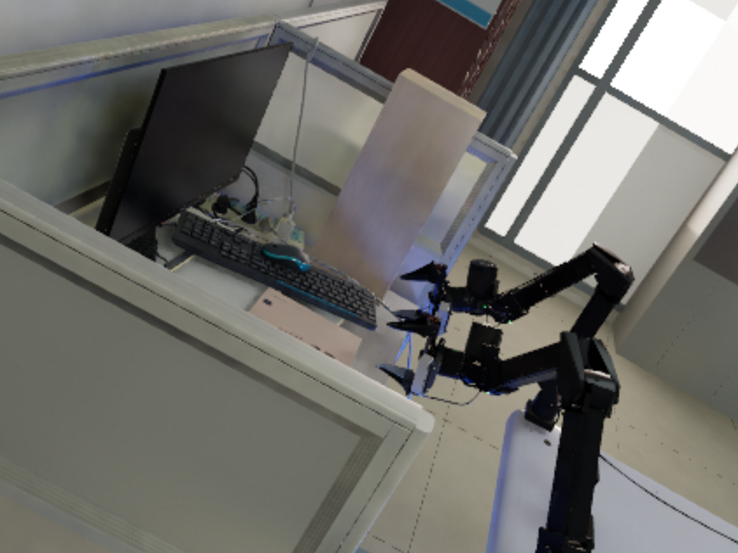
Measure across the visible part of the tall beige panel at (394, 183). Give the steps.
Real size ≈ 20.5 cm
Edge pixels: (355, 161), (435, 206)
Size in pixels = √((435 - 355)² + (206 - 161)²) = 92 px
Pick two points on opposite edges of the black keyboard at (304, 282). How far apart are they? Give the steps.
Real size ≈ 44.4 cm
Edge pixels: (175, 225), (375, 314)
Size in pixels = √((375 - 175)² + (314 - 225)²) = 219 px
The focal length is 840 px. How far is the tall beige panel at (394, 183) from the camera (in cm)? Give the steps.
Distance = focal length · real size / size in pixels = 840 · 20.5 / 92 = 187.2 cm
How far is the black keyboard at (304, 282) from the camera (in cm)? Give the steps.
Distance = focal length · real size / size in pixels = 840 · 44.4 / 219 = 170.3 cm
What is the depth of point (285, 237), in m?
1.970
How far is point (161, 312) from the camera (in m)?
0.782
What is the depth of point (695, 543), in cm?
178.2
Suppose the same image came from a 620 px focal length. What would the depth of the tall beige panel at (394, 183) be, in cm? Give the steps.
Distance = focal length · real size / size in pixels = 620 · 20.5 / 92 = 138.2 cm
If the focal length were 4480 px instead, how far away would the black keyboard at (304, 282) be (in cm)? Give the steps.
Distance = focal length · real size / size in pixels = 4480 · 44.4 / 219 = 908.3 cm
